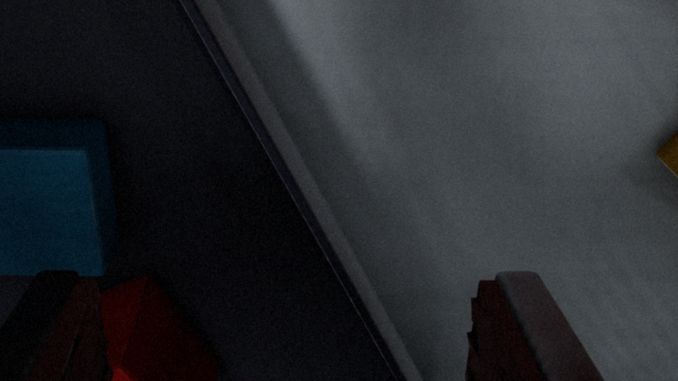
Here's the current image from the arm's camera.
Tell me how far the end effector's fingertips are from the small blue block at (59, 181).
roughly 5.7 cm

Determine if the end effector, advanced 7 cm along its pointing direction, would still be short of the spot at pixel (285, 203). (Y/N)
N

How far laterally do the gripper fingers have to travel to be aligned with the spot at pixel (285, 203)?
left 0.1 cm

